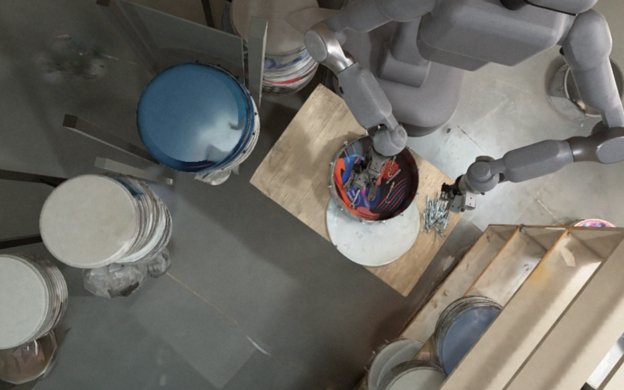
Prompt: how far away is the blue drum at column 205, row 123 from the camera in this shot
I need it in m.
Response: ~1.7 m

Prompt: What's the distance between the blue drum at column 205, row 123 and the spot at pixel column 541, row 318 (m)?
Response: ~1.3 m

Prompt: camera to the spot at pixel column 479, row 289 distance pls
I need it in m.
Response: ~2.0 m

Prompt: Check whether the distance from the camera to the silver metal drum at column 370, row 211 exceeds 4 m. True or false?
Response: false

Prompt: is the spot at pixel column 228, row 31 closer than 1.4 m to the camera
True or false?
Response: false

